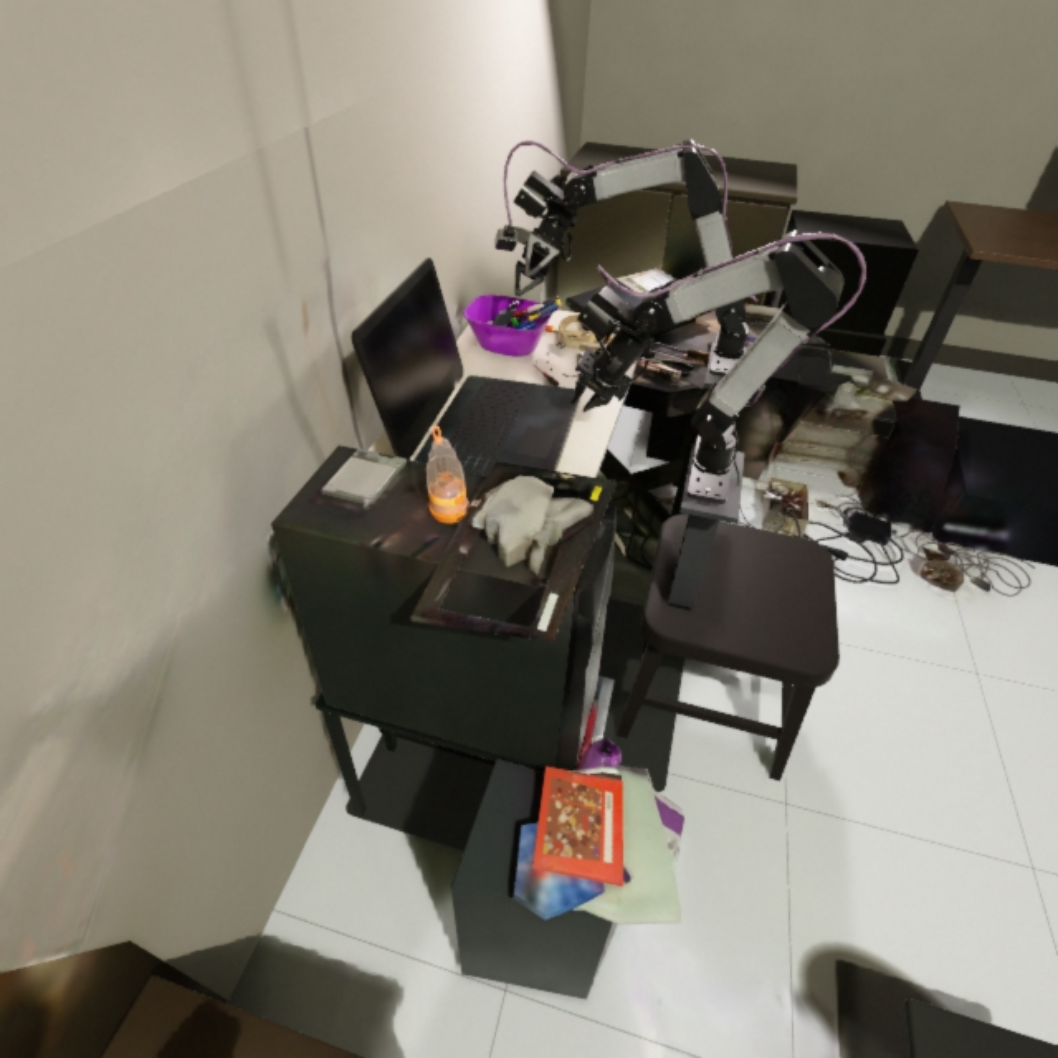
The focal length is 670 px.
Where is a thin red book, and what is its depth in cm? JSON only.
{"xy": [586, 848], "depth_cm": 104.3}
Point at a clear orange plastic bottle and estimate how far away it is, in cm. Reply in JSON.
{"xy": [452, 506], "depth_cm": 93.7}
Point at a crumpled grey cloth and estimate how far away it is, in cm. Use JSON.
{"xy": [518, 509], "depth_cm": 90.1}
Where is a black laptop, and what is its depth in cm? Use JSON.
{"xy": [414, 326], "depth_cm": 126.7}
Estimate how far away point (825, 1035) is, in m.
1.295
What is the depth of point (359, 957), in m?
1.366
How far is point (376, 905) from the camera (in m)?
1.439
